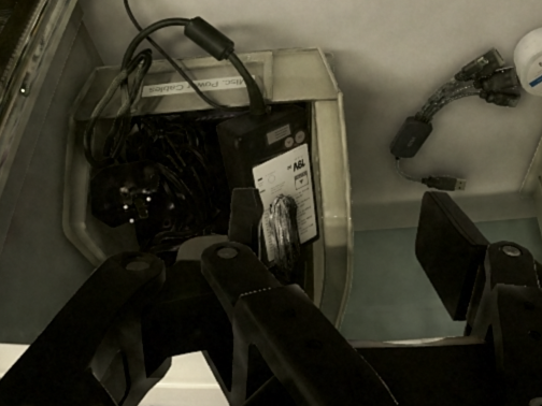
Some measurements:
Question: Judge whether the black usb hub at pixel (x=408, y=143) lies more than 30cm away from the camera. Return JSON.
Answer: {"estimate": true}

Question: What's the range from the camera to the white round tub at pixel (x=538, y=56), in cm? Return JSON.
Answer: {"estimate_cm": 42.5}

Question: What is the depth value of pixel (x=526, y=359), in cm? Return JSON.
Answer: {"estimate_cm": 8.0}

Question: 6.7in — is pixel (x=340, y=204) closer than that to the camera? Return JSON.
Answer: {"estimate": false}

